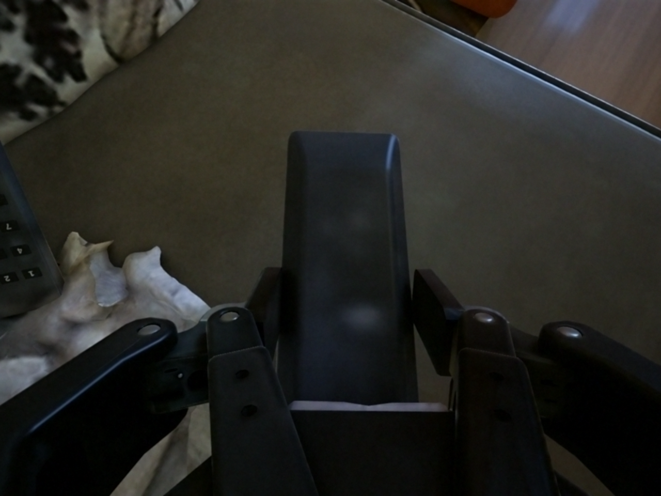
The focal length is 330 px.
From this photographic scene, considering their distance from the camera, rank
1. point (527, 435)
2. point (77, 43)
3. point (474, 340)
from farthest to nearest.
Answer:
point (77, 43), point (474, 340), point (527, 435)

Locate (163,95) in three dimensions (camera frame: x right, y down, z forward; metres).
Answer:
(-0.139, -0.127, 0.277)

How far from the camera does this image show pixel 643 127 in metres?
0.297

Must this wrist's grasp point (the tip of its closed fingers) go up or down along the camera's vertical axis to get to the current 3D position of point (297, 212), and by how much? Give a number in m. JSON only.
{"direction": "up", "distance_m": 0.030}

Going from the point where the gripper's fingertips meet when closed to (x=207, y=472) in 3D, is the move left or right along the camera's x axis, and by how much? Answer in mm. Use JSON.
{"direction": "left", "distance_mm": 25}

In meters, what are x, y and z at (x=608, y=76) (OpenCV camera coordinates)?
(0.662, -0.408, 0.788)

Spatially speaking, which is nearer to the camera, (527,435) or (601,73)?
(527,435)

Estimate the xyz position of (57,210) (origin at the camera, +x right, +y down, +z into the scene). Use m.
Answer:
(-0.215, -0.030, 0.260)

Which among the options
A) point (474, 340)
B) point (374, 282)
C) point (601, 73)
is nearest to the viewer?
point (474, 340)

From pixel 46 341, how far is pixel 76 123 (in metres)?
0.182

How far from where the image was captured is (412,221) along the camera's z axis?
0.249 metres

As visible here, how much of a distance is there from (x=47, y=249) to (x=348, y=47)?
0.275 metres

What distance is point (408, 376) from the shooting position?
0.116m

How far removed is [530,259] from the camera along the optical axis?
0.244 m

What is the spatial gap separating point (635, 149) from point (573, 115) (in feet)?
0.186

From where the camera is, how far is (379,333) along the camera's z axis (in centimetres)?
11.7

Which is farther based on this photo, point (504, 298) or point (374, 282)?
point (504, 298)

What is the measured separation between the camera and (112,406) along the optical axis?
77 mm

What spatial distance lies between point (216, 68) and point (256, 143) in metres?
0.080

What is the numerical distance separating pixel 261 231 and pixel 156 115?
5.30 inches

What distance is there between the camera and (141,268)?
0.220 metres

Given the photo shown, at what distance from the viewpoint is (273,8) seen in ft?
0.988

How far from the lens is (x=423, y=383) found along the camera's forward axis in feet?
0.745

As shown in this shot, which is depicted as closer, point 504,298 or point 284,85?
point 504,298

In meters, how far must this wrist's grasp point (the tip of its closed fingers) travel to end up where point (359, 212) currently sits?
0.031

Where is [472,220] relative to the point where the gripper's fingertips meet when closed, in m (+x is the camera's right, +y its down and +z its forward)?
(0.101, -0.037, 0.114)

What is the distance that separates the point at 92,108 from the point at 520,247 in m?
0.362
